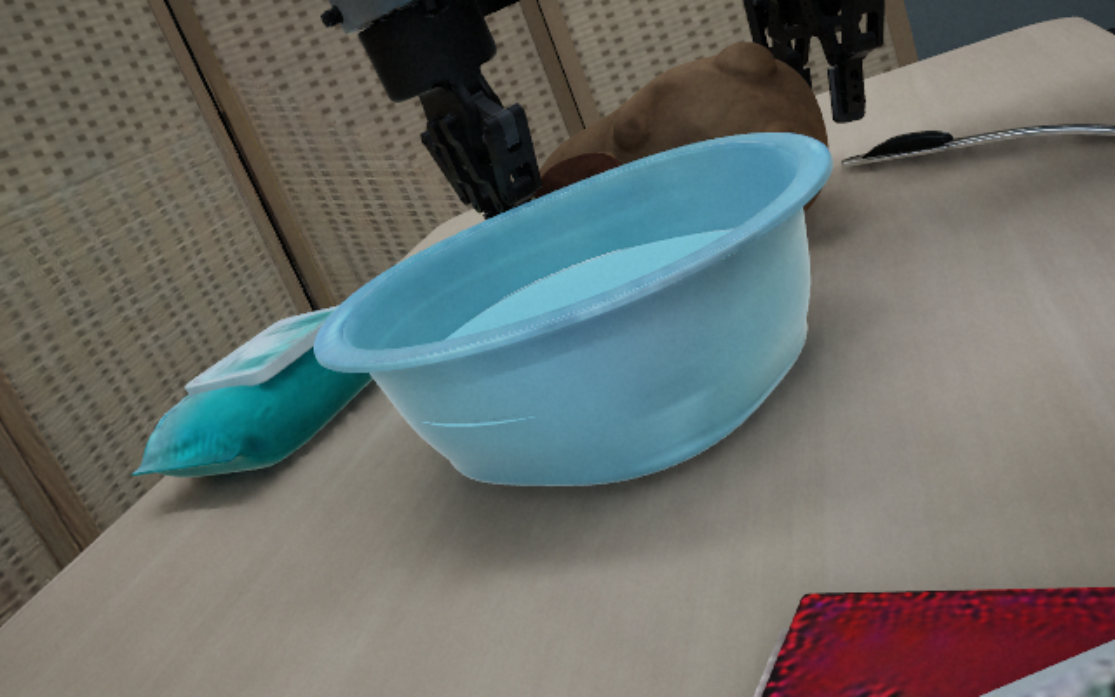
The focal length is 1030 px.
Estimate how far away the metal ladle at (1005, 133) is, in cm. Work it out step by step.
True span ~ 15.9 cm
Edges: (869, 150), (1098, 123)
Span in the image = sqrt((1098 - 869)**2 + (150 - 123)**2) = 231 px
Distance from the camera = focal length * true span / span in the image = 1030 * 15.9 / 231 = 70.9 cm
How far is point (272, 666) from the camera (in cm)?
41.2
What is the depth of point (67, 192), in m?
1.09
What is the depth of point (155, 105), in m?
1.23
